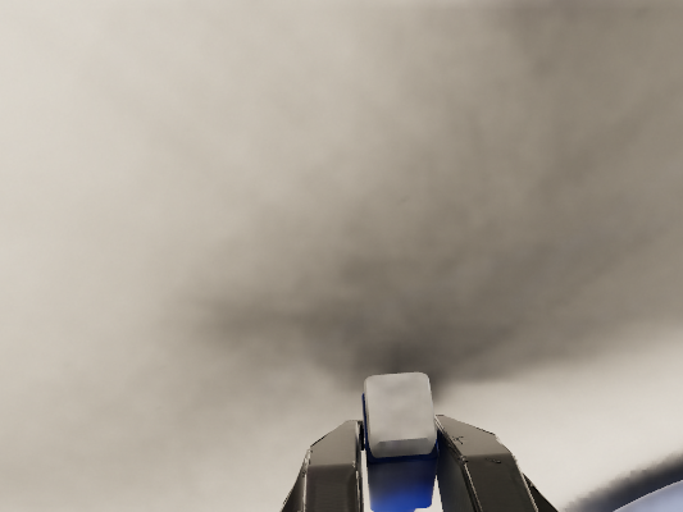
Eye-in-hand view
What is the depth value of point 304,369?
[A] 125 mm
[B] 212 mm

[A]

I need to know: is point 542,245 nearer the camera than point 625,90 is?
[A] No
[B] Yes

[A]

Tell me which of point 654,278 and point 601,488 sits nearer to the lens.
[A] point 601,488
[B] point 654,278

[B]

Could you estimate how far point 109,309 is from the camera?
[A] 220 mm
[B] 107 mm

[B]

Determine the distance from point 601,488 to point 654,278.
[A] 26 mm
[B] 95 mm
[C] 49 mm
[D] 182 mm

[B]

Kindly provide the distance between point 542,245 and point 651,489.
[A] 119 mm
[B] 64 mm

[A]

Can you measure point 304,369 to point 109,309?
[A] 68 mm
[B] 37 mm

[B]

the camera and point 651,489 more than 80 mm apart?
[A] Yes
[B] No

[A]

